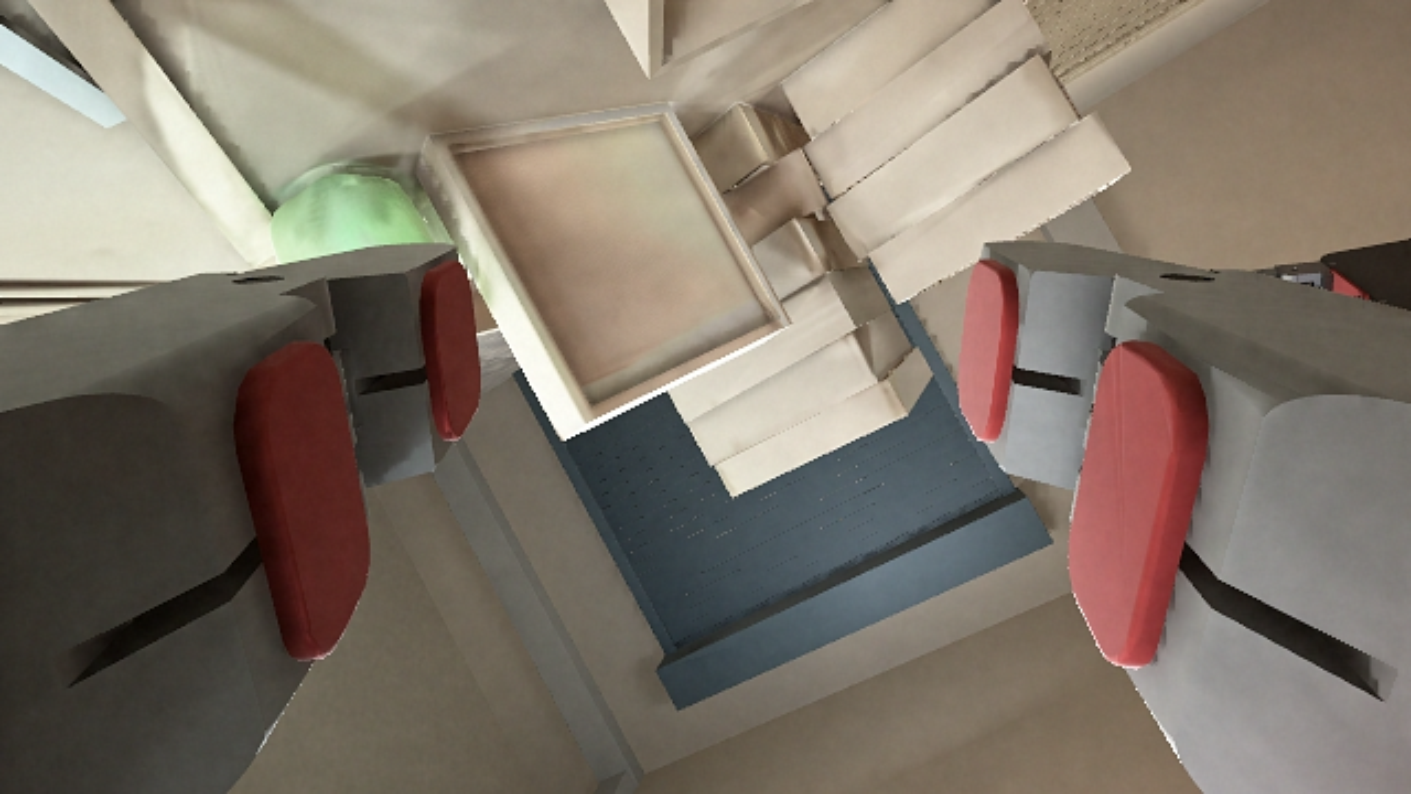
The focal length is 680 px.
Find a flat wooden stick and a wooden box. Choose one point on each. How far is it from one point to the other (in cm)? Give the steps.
Flat wooden stick: pixel (89, 38), depth ≈ 24.5 cm
Wooden box: pixel (655, 285), depth ≈ 49.1 cm
Offset in the image plane ≈ 19.1 cm
Depth offset = 49.1 − 24.5 = 24.6 cm
Total distance = √(offset in the image plane² + depth offset²) = √(19.1² + 24.6²) = 31.1 cm
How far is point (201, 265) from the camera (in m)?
0.42
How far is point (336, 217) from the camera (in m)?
0.38
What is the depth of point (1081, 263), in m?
0.11
